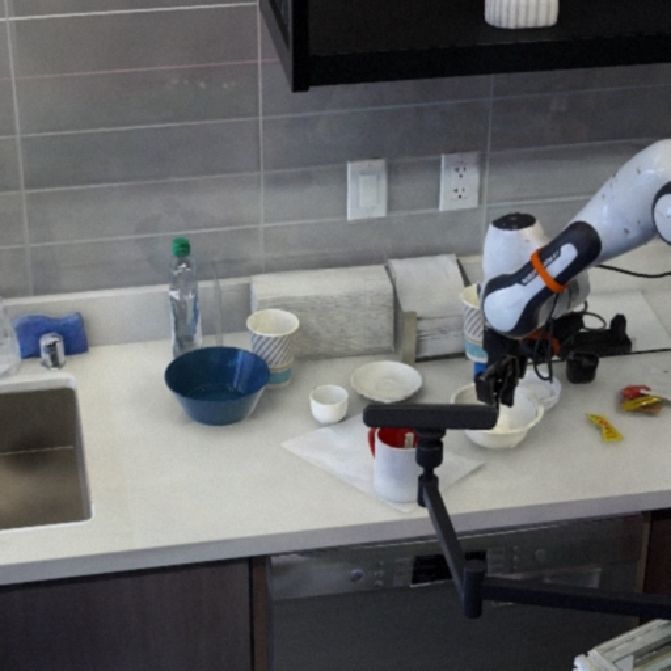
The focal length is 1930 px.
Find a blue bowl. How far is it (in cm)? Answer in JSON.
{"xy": [206, 383], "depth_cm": 328.4}
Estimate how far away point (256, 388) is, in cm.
324.8
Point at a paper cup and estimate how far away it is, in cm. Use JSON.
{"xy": [271, 328], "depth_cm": 330.6}
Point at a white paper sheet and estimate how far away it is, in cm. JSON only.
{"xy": [330, 451], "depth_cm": 313.5}
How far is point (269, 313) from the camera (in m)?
3.294
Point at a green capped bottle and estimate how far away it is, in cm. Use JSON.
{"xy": [186, 313], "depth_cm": 330.2}
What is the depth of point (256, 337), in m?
3.237
